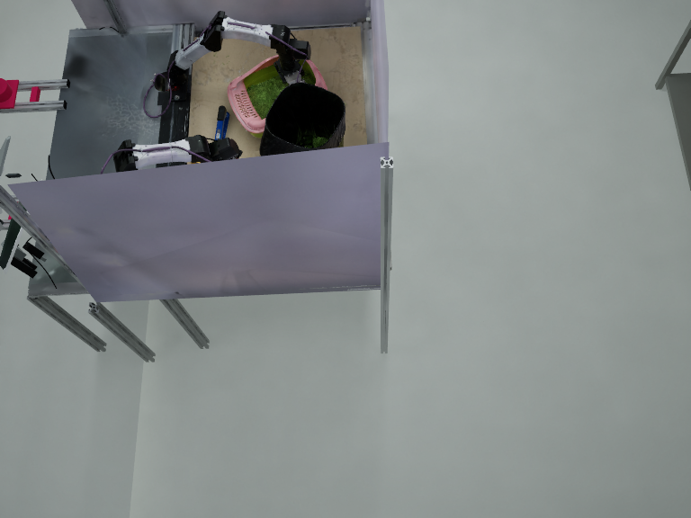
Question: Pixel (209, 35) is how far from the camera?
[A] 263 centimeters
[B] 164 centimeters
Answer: A

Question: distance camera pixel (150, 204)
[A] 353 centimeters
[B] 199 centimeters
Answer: B

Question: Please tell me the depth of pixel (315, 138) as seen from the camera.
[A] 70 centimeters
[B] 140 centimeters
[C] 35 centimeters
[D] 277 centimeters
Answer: D

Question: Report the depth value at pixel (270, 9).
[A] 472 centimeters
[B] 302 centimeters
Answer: B

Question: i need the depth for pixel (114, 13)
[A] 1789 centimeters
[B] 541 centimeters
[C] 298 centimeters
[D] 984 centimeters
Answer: C

